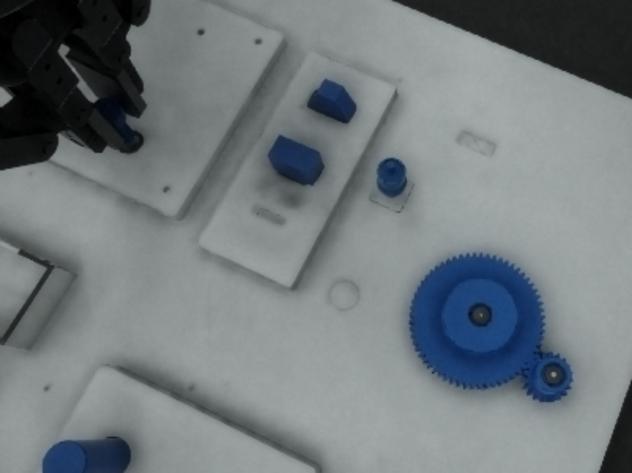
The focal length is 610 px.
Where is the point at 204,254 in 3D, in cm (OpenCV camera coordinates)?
(-5.2, 0.9, 30.7)

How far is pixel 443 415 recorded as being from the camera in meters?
0.269

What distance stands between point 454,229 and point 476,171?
33 millimetres

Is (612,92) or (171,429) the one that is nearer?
(171,429)

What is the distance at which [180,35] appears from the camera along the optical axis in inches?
13.16

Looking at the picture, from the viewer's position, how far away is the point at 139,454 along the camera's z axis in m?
0.271

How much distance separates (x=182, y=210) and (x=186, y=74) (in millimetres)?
72

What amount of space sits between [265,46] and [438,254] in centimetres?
14.1

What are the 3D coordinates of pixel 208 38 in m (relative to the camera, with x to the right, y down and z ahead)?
(-0.053, -0.102, 0.332)

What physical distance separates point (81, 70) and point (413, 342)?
182mm

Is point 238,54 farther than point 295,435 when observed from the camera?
Yes

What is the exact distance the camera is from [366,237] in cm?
29.9

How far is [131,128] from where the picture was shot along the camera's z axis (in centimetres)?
32.2

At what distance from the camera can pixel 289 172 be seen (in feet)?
0.980

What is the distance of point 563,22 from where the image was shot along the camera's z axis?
1.069ft

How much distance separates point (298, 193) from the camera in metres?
0.301
